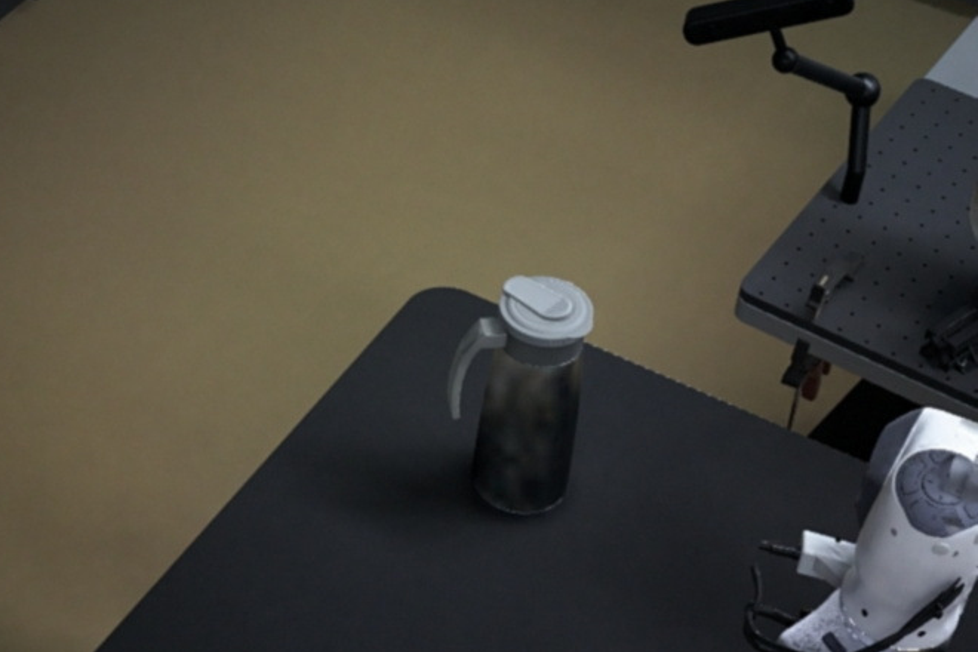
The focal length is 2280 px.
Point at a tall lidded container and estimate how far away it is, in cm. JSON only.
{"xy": [523, 470], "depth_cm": 217.2}
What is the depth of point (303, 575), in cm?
214.3
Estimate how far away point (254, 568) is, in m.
2.145
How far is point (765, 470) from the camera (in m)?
2.289
